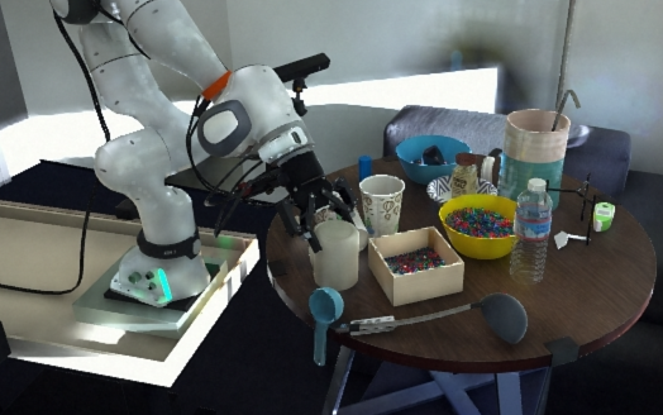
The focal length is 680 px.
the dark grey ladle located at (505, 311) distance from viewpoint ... 104cm
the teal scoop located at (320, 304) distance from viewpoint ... 116cm
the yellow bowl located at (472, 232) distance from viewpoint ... 133cm
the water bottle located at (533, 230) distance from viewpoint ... 115cm
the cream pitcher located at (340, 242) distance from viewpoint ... 116cm
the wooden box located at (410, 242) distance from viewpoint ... 128cm
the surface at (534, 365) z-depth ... 106cm
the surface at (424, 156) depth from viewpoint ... 157cm
